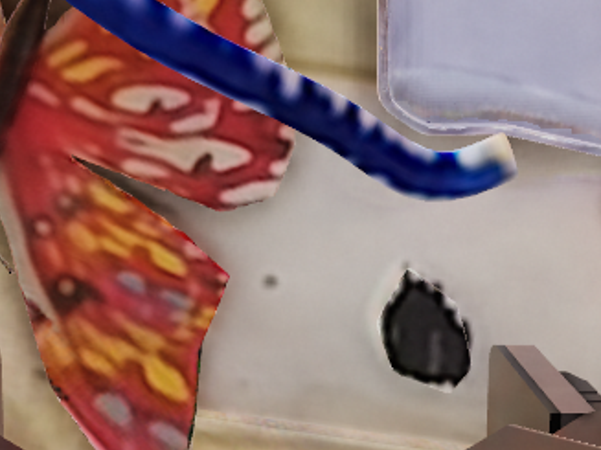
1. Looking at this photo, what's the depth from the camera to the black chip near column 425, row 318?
10.5 in
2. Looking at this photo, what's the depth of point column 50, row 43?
9.8 in
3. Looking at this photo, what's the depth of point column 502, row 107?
10.0 in
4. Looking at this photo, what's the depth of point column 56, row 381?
10.6 in
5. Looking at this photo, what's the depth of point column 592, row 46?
9.9 in
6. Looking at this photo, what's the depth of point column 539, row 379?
6.6 in
